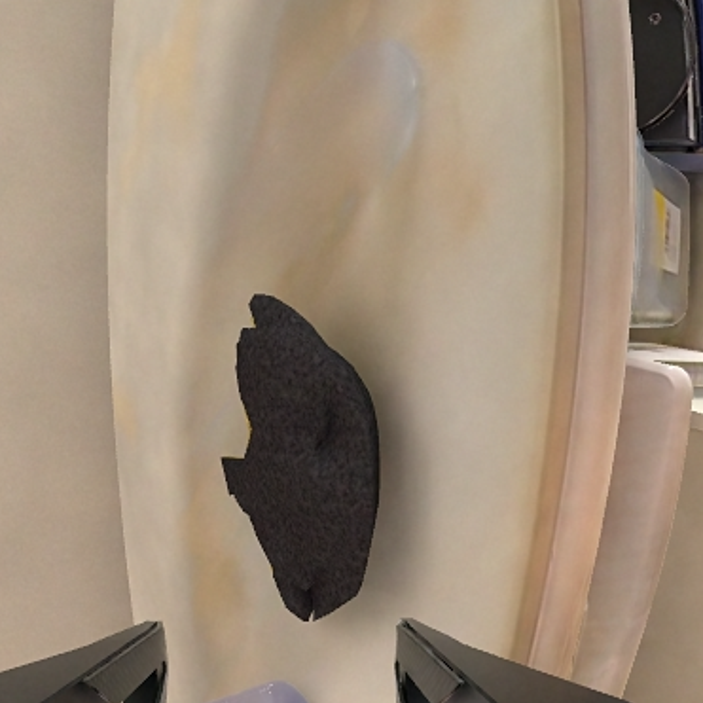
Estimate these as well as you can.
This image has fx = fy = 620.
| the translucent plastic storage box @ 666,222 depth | 43.4 centimeters |
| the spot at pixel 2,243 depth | 51.4 centimeters |
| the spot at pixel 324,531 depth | 24.9 centimeters |
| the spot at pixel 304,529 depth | 25.8 centimeters |
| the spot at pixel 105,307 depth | 58.3 centimeters |
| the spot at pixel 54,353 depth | 55.4 centimeters |
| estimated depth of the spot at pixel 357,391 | 24.3 centimeters |
